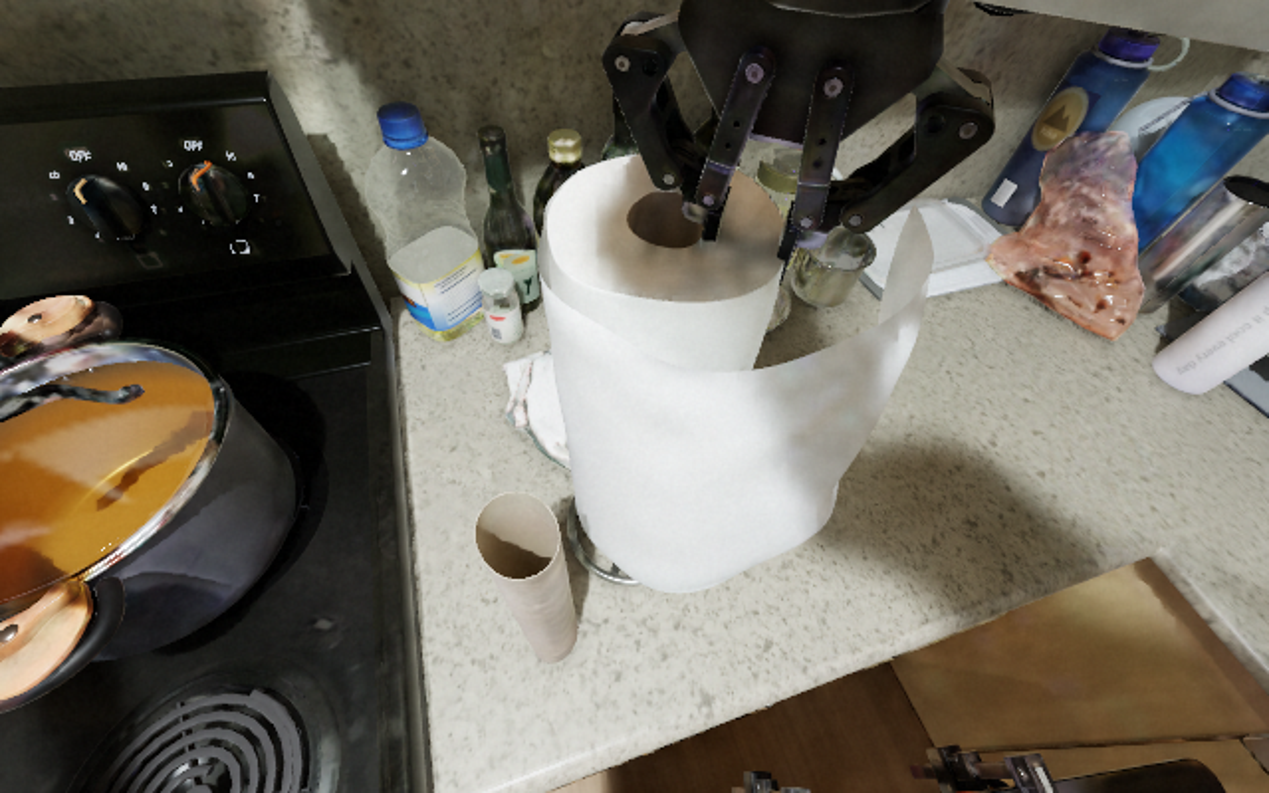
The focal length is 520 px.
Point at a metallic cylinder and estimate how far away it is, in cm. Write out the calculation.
Location: (1168, 274)
Endpoints: (1181, 220), (1216, 263)
Size in the image = √((1216 - 1181)² + (263 - 220)²) = 55 px
Actual size ≈ 7.4 cm
Distance = focal length × actual size / size in the image = 520 × 7.4 / 55 = 70.0 cm
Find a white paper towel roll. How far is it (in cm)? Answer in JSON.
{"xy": [647, 300], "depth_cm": 22.0}
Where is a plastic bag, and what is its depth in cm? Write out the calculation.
Location: (1075, 250)
Endpoints: (1047, 307), (1136, 162)
Size in the image = √((1136 - 1047)² + (307 - 162)²) = 170 px
Actual size ≈ 23.2 cm
Distance = focal length × actual size / size in the image = 520 × 23.2 / 170 = 71.0 cm
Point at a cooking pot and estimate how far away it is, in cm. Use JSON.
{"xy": [246, 472], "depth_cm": 41.9}
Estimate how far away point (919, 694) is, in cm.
110.7
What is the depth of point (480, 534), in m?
0.281
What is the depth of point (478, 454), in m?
0.604
